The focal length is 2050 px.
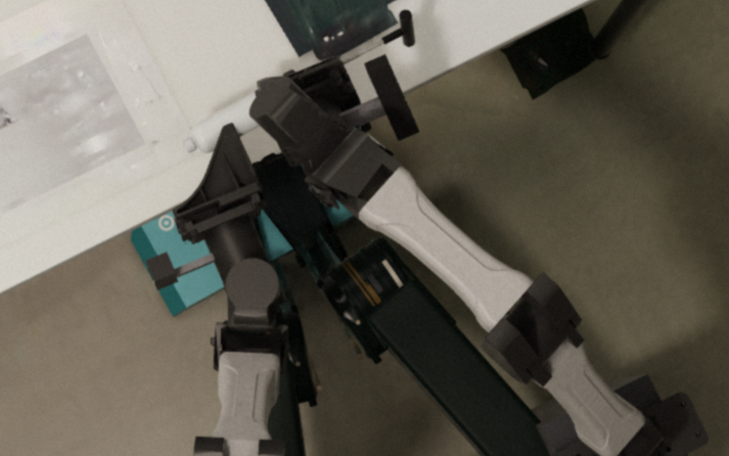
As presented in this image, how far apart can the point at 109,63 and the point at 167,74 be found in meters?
0.068

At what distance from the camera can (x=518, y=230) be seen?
123.71 inches

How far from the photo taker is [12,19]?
7.876ft

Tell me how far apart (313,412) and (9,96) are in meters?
0.900

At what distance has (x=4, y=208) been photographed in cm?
237.8

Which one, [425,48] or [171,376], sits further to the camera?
[171,376]

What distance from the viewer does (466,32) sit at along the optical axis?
2.414 m

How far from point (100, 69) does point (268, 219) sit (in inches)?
28.79

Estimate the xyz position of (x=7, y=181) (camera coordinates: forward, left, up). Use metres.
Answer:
(2.381, 0.413, 0.054)

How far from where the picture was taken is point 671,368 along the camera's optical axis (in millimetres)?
3126

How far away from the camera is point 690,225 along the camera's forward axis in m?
3.150

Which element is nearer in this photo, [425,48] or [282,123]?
[282,123]

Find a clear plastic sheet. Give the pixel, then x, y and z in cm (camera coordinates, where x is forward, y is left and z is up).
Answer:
(82, 99), at (239.3, 32.9, 15.0)

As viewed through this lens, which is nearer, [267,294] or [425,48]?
[267,294]

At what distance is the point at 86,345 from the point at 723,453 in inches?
38.71

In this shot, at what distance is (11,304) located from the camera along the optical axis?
3112 millimetres

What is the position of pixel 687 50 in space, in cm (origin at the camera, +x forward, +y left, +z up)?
(317.7, -50.3, 27.6)

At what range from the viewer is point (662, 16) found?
3182 mm
